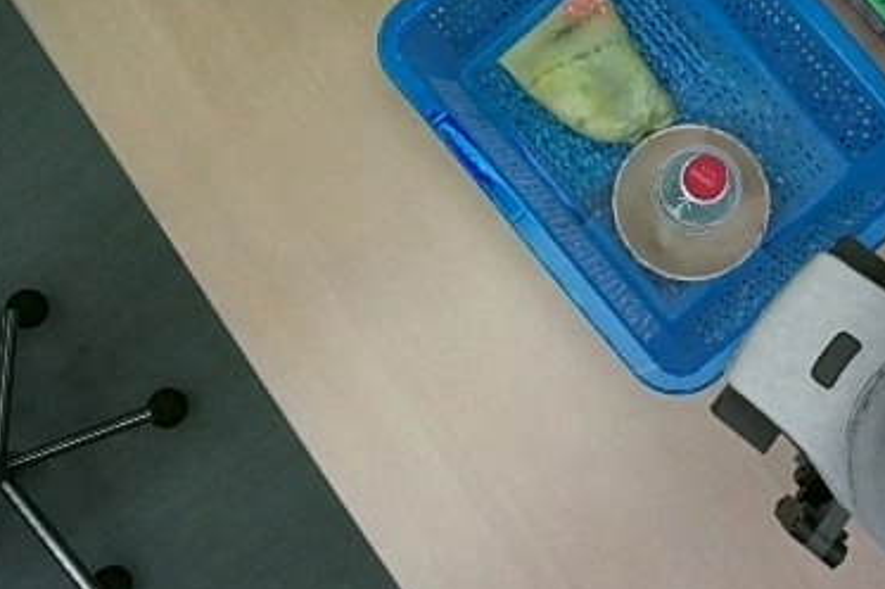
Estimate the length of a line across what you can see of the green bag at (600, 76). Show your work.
True size ≈ 8.5 cm
Opposite edges: (557, 116), (635, 46)
Size in pixels = sqrt((635 - 557)^2 + (116 - 46)^2) = 105 px
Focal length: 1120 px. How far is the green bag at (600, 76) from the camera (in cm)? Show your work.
Depth = focal length * true size / size in pixels = 1120 * 8.5 / 105 = 90.7 cm
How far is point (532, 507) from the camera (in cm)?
87.2
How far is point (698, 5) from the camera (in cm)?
91.5
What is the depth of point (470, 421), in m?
0.881
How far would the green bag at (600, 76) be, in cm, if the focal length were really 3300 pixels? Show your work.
Depth = focal length * true size / size in pixels = 3300 * 8.5 / 105 = 267.1 cm
